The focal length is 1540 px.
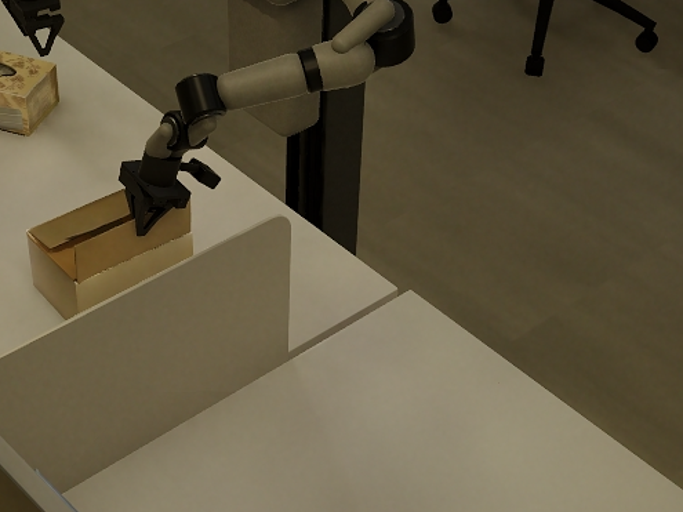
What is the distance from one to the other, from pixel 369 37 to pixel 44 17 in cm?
62.3

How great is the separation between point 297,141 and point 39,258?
68.4cm

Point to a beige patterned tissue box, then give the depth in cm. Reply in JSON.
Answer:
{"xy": [17, 89], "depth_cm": 274.2}

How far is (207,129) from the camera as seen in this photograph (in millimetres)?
2169

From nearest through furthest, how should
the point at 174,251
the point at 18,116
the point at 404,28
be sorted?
the point at 404,28 → the point at 174,251 → the point at 18,116

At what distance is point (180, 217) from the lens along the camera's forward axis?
2364 mm

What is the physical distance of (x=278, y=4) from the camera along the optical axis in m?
2.52

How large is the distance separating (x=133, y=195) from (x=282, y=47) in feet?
1.50

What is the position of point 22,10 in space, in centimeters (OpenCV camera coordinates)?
(-51.5, -39.7, 248.6)

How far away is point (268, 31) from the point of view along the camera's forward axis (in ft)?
8.52

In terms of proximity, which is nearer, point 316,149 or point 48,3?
point 48,3

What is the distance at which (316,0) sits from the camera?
2.58 meters

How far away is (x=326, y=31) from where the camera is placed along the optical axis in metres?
2.70

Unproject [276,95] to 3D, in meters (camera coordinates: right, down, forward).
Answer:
(-0.092, -0.226, 2.178)

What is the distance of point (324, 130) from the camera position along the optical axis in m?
2.83

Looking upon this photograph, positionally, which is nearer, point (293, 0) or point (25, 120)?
point (293, 0)

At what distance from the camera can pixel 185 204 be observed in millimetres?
2285

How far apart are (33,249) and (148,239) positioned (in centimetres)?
19.1
